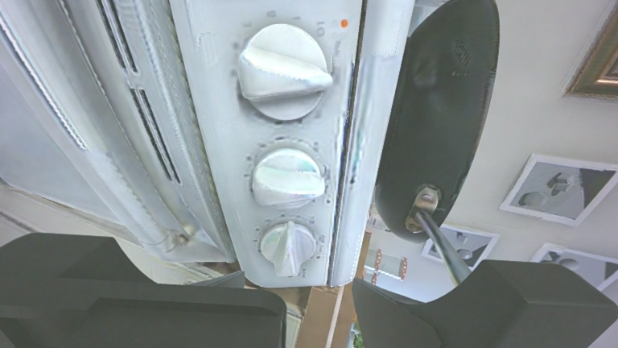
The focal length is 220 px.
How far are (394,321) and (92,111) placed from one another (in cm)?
25.7

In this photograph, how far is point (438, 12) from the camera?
0.21 meters

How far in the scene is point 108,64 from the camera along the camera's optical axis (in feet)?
0.48

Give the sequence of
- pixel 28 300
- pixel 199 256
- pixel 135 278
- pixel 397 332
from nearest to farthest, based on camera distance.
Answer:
pixel 28 300, pixel 135 278, pixel 397 332, pixel 199 256

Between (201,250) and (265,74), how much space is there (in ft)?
0.61

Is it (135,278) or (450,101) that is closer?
(135,278)

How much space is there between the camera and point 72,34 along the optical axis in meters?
0.14

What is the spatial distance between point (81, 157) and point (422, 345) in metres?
0.18

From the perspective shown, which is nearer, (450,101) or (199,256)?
(450,101)

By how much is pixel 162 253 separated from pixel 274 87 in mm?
165

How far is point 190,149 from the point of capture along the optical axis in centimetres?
16.9

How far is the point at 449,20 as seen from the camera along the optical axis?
0.18m

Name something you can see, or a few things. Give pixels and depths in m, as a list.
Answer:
- frying pan (426, 105): 0.175 m
- jar (397, 264): 0.826 m
- stove knob (281, 93): 0.111 m

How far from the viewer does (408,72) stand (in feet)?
0.66

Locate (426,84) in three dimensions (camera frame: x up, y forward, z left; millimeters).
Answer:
(74, 178, -96)

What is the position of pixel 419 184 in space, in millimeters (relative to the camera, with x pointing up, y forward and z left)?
(-9, 186, -95)

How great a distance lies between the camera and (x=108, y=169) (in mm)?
127

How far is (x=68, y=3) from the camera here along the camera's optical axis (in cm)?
13.4
